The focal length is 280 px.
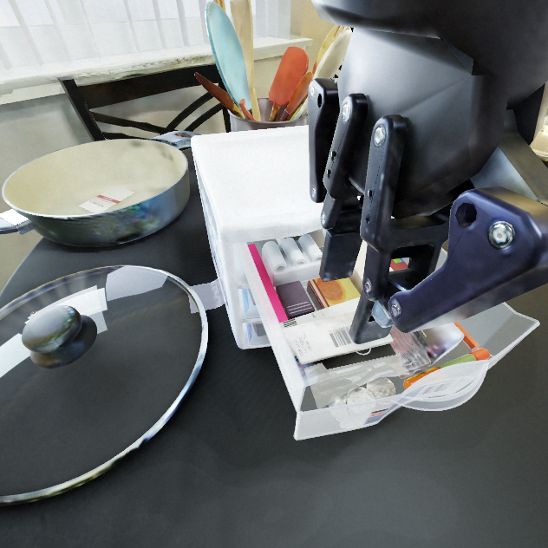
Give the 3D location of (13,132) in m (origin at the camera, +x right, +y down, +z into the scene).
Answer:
(-0.612, -0.333, 0.709)

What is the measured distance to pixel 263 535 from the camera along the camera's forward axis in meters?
0.216

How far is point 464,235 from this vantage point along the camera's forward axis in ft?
0.221

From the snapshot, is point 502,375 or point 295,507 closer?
point 295,507

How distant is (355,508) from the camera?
0.741 ft

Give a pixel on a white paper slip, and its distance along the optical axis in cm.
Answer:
(314, 316), 20.6 cm

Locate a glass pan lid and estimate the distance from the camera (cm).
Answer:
(85,347), 29.5 cm

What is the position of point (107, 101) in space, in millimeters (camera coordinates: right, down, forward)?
(-423, -440, 758)

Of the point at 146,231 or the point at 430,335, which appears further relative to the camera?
the point at 146,231

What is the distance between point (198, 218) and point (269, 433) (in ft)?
1.232

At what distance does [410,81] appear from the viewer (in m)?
0.081

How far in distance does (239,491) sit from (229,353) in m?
0.131

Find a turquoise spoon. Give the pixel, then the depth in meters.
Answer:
[231, 65], 0.385 meters

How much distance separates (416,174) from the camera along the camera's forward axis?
0.277ft

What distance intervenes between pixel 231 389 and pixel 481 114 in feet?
0.974

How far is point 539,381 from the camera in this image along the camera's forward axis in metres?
0.298

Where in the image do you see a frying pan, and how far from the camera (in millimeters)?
[101, 167], 601 millimeters

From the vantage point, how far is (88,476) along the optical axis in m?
0.239

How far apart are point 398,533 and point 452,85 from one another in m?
0.295

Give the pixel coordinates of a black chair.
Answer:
[179, 79]

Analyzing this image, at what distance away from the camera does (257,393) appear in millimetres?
294

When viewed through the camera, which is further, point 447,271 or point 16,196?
point 16,196
